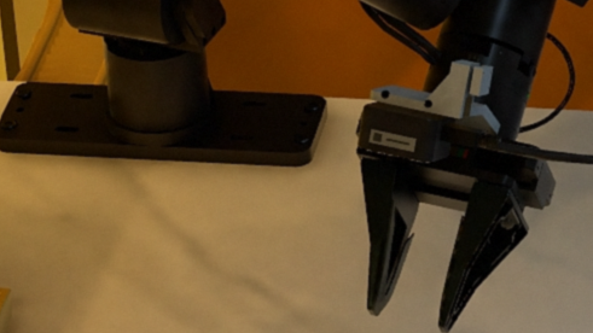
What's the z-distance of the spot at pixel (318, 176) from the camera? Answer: 8.2 ft
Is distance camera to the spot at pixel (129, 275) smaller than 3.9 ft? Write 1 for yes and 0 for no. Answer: 0
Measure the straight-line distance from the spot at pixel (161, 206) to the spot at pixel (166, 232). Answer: 0.1 ft
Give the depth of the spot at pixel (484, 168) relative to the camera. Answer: 7.3 ft
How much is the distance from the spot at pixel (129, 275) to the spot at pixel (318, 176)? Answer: 0.5 ft
